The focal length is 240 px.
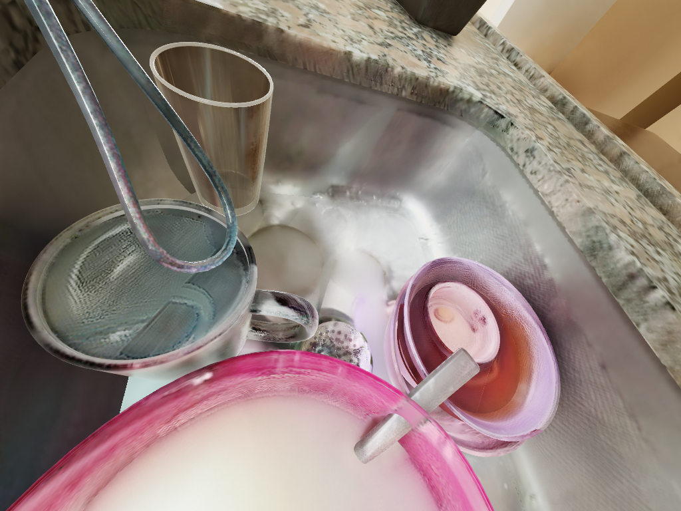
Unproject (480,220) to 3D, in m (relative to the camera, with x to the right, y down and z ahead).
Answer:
(0.143, -0.036, 0.247)

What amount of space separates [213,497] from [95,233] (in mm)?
120

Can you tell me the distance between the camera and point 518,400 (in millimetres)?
163

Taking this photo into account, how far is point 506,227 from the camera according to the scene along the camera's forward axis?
0.223 meters

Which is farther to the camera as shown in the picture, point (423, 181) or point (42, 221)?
point (423, 181)

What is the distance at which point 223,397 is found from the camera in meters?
0.111

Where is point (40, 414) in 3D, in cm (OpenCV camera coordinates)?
(-14.3, 7.6, 11.5)

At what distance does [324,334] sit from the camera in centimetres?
19.5

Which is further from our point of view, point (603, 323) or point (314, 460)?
point (603, 323)

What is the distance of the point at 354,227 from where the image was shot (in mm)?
269

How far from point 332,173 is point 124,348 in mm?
238

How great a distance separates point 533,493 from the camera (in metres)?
0.183

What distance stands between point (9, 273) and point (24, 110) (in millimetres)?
74

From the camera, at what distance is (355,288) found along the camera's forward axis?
0.754 feet

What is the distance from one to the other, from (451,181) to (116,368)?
306 millimetres

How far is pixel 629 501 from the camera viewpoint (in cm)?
14.6

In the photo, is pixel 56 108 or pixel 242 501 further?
pixel 56 108
